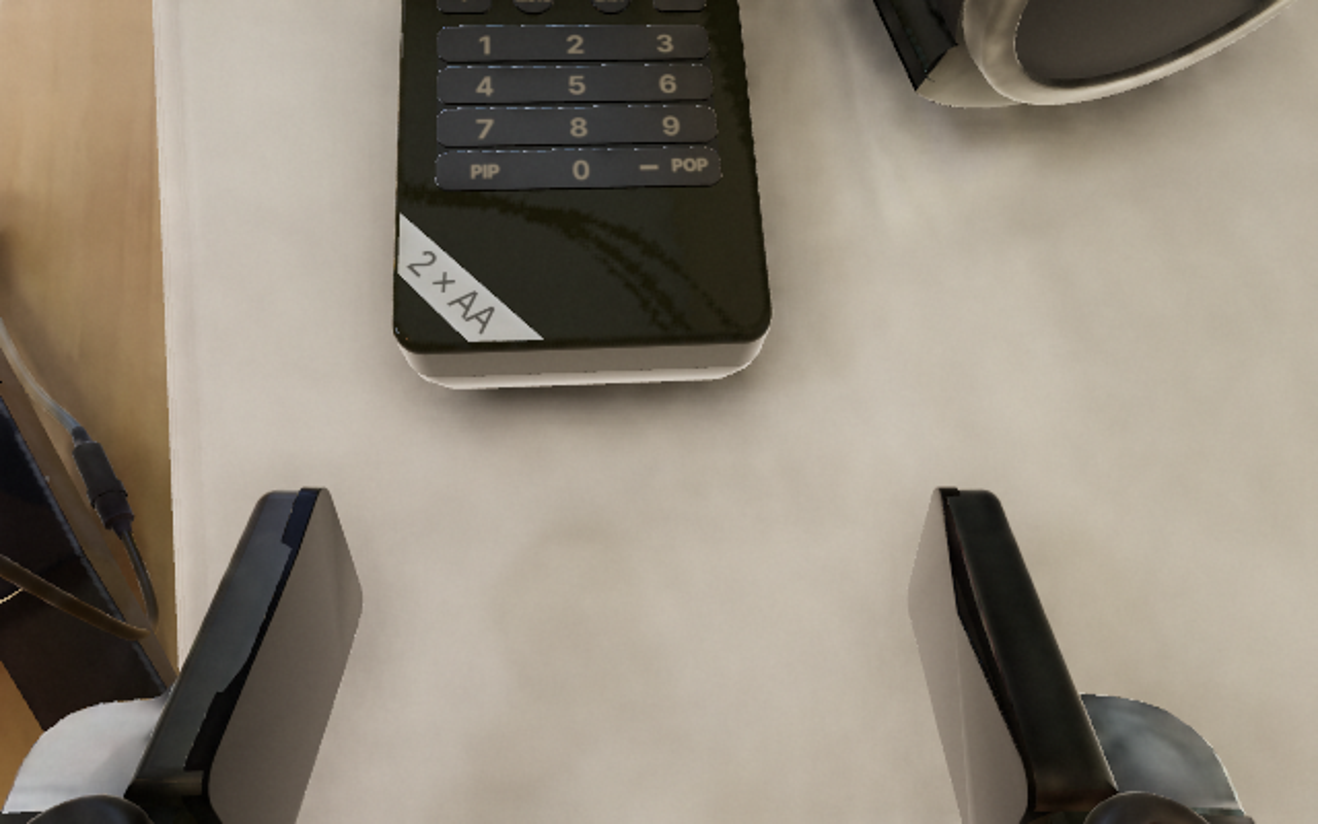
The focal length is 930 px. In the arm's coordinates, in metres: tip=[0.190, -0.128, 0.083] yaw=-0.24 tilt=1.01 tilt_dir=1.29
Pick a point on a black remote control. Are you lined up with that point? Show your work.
Black remote control: pixel (610, 239)
Where the gripper would land if lowered straight down: (625, 541)
Offset right in the picture: about -0.004 m
Offset up in the picture: about 0.040 m
Picture right, in the arm's axes = (cos(yaw), sin(yaw)) = (cos(-0.24), sin(-0.24)) = (0.971, -0.238)
Picture up, in the arm's axes = (-sin(yaw), cos(yaw)) = (0.238, 0.971)
Move = offset right * picture right + offset up * picture up = -0.004 * (0.971, -0.238) + 0.040 * (0.238, 0.971) = (0.006, 0.040) m
Target = tip + move = (0.190, -0.128) + (0.006, 0.040) = (0.196, -0.088) m
Distance to move = sqrt(0.006^2 + 0.040^2) = 0.040 m
Lined up (within 0.02 m)? 0.040 >= 0.02, so no
